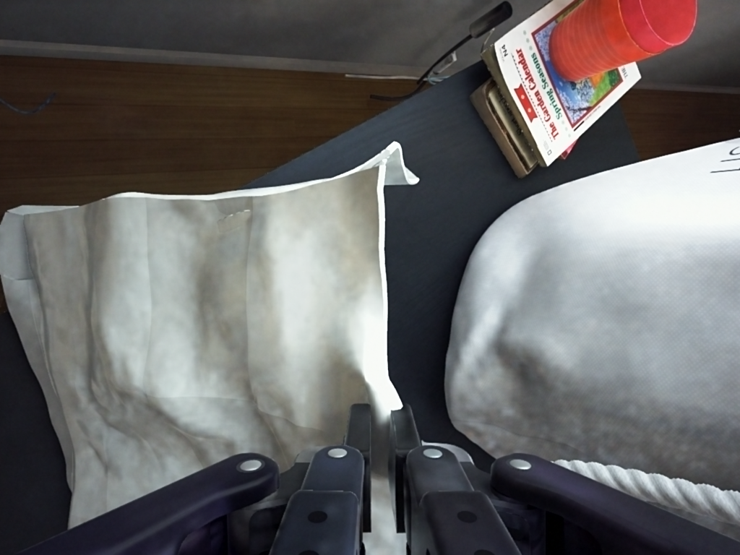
<question>Which is the more distant of the point at x=134, y=493 and the white book near x=519, y=69?</question>
<answer>The white book near x=519, y=69</answer>
<question>checking depth order, the point at x=482, y=426 or the point at x=280, y=322 nearer the camera?</question>
<answer>The point at x=280, y=322</answer>
<question>I want to know how far the point at x=527, y=52 is from the camera. In inches, please.</question>
<answer>16.3 inches</answer>
<question>From where the camera sits, does the point at x=95, y=516 lie nearer than the point at x=601, y=181?</question>
<answer>Yes</answer>
<question>Give me the range from the camera to the point at x=224, y=308. In inches, please.</question>
<answer>7.7 inches</answer>
<question>How far is the point at x=95, y=516 from the white book near x=519, y=69? In inches, please.</question>
<answer>19.9 inches</answer>
